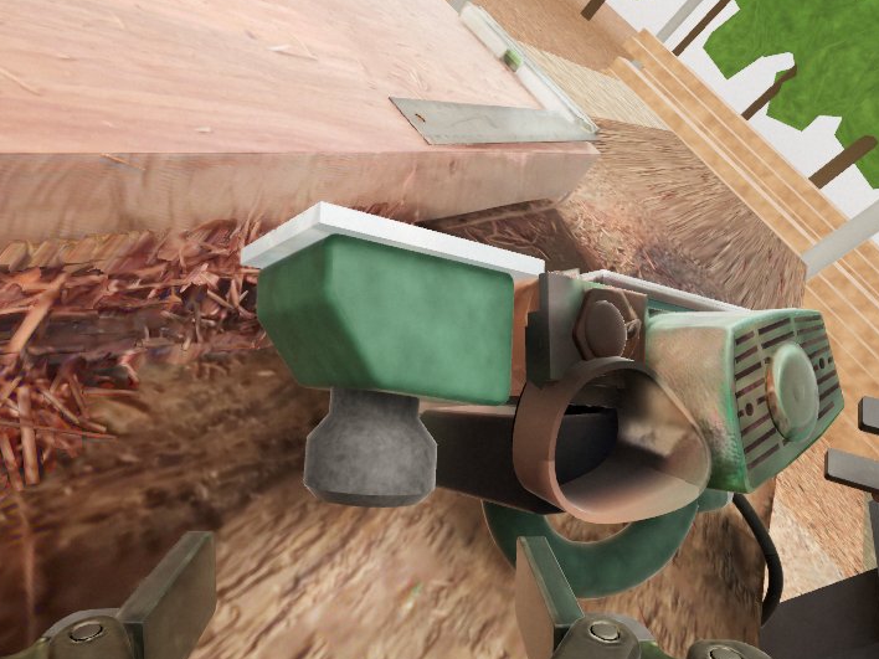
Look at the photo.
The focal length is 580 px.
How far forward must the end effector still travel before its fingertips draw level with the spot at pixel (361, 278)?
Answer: It's 5.5 centimeters.
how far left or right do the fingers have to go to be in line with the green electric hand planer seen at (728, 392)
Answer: About 13.4 centimeters right, I think.
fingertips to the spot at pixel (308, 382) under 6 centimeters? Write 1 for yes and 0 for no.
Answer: 0
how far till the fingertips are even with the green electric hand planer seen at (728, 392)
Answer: Approx. 7.3 centimeters.
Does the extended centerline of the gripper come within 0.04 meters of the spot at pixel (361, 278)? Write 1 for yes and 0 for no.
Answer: 0
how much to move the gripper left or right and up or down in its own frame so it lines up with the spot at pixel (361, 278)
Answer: Shift 0.6 centimeters left and 7.2 centimeters up.
